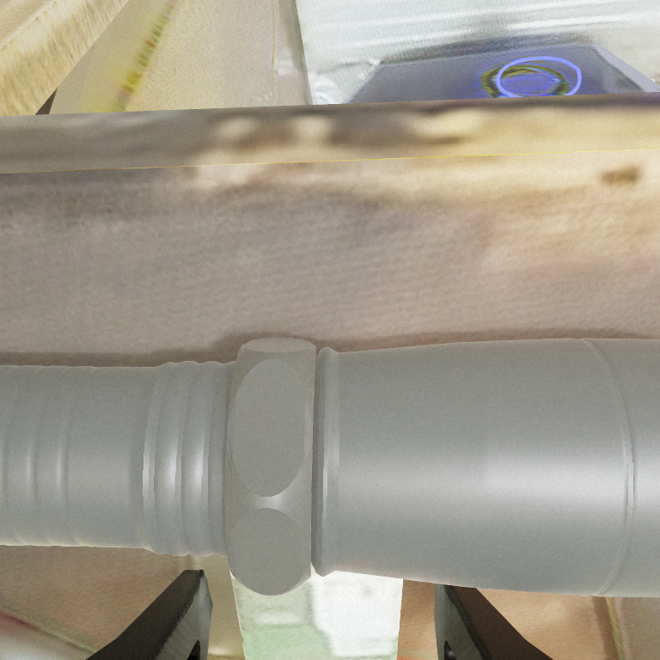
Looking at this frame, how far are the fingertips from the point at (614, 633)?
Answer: around 7.0 centimetres
